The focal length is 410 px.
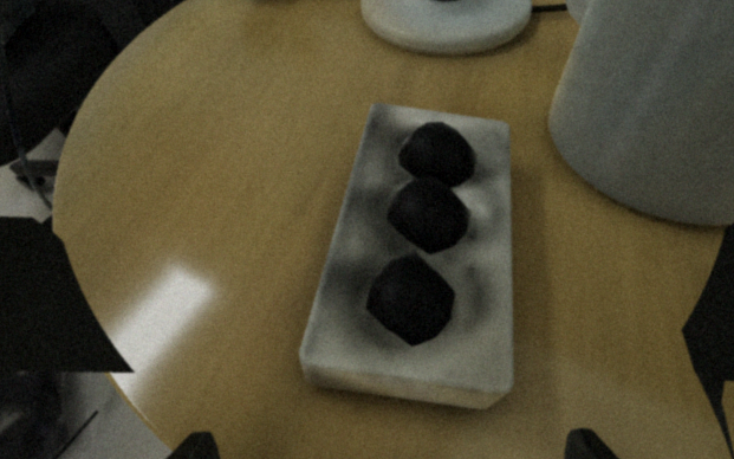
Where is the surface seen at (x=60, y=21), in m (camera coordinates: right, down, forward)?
(-0.525, -0.357, 0.753)

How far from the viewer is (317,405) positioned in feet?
0.567

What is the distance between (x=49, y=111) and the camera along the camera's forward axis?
2.268ft

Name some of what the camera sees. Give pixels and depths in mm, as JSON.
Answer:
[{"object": "white rectangular block", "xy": [376, 308], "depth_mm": 160}]

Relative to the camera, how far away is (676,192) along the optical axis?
0.199 m

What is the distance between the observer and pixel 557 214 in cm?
22.5

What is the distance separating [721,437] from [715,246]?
0.326 feet

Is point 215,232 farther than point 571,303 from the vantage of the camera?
Yes

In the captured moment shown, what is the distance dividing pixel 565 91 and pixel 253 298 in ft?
0.683

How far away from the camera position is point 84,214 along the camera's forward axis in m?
0.247

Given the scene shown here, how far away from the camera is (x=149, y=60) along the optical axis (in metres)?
0.343

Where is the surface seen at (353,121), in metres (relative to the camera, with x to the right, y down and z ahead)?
(-0.008, -0.073, 0.284)

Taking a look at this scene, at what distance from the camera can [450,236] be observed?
6.96 inches

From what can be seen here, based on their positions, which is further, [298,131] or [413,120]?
[298,131]

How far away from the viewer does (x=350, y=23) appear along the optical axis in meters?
0.364

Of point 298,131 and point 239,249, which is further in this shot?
point 298,131

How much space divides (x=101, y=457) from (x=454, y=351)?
0.933 meters

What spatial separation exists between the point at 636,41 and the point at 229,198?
0.724ft
